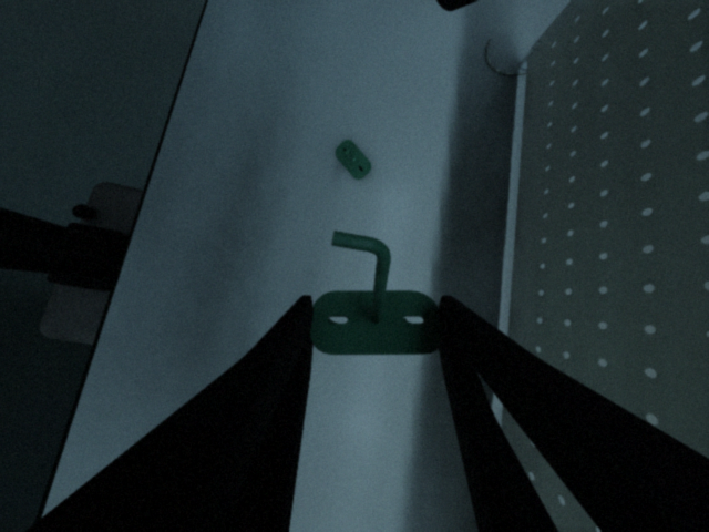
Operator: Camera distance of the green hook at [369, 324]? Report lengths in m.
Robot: roughly 0.083 m
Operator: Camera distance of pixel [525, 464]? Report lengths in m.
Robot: roughly 0.216 m
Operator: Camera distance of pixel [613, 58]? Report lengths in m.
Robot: roughly 0.212 m
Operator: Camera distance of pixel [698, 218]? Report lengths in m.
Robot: roughly 0.143 m
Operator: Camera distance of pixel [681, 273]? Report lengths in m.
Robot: roughly 0.145 m
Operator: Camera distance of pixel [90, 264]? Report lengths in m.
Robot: roughly 0.598 m
